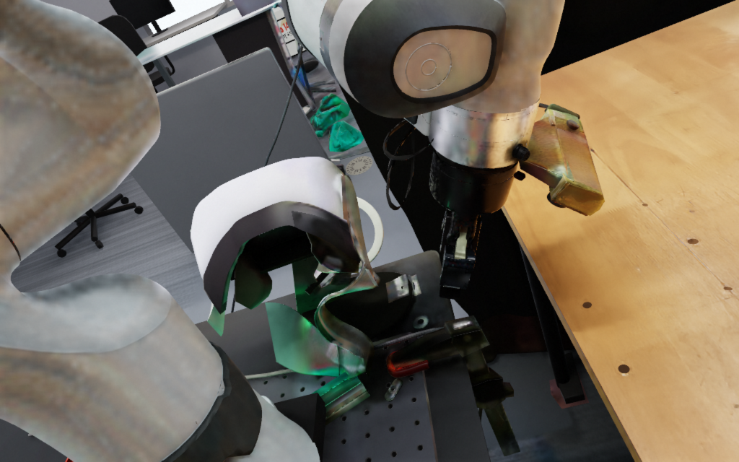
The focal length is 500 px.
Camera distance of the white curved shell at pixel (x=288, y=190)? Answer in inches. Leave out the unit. 19
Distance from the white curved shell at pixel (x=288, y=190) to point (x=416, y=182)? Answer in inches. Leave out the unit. 31
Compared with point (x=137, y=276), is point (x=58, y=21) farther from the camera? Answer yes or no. no
